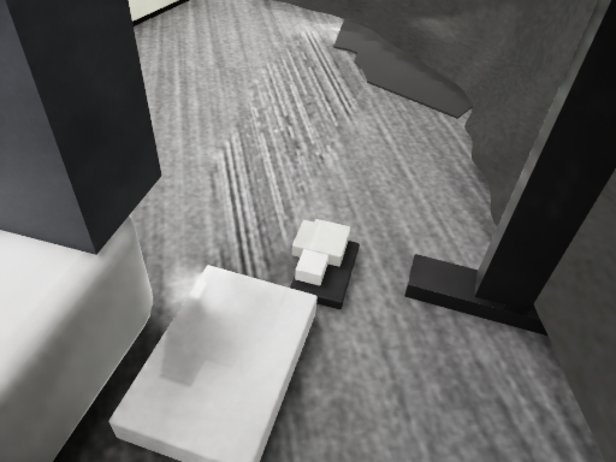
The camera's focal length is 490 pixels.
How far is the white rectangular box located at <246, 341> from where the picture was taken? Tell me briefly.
Estimated at 64.9 cm.
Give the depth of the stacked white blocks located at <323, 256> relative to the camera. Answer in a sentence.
The depth is 76.6 cm.
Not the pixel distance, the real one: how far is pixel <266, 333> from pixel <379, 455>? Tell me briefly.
About 20.6 cm apart.
